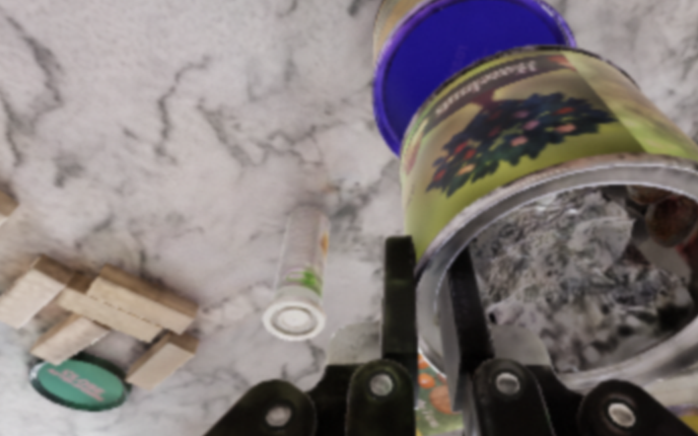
<question>What distance separates the wooden block at pixel (134, 288) from the green lid at pixel (102, 386)?</question>
<answer>The wooden block at pixel (134, 288) and the green lid at pixel (102, 386) are 6.2 inches apart.</answer>
<question>How far off is the surface at (487, 408) from whoever took this picture?</question>
<answer>From the lens, the surface at (487, 408) is about 3.3 inches away.</answer>
<question>How far does the small white container at pixel (309, 258) lie from the point of view of this shot?</question>
<answer>From the lens, the small white container at pixel (309, 258) is about 11.3 inches away.</answer>
<question>Between the surface at (556, 114) and the green lid at pixel (102, 386), how much farther out is the latter?</question>
<answer>Compared with the surface at (556, 114), the green lid at pixel (102, 386) is farther from the lens by 14.1 inches.</answer>
<question>How far from the camera would you say the wooden block at pixel (134, 288) is?</question>
<answer>Relative to the camera, the wooden block at pixel (134, 288) sits at a depth of 14.4 inches.</answer>
